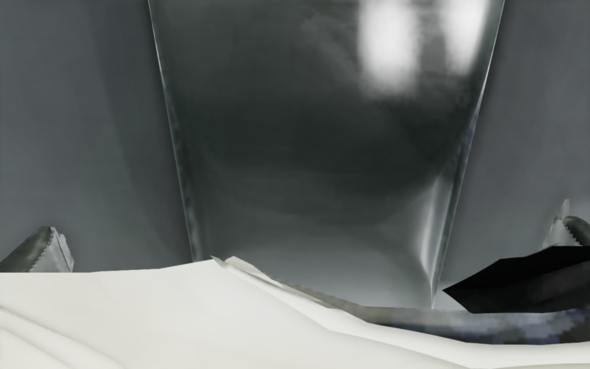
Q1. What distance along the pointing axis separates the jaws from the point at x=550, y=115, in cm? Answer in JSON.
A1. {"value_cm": 2}

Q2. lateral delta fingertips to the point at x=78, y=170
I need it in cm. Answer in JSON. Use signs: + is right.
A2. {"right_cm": -5}

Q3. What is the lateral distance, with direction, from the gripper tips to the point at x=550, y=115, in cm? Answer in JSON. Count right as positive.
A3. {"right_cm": 5}

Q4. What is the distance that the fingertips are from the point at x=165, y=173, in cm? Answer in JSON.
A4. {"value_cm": 4}

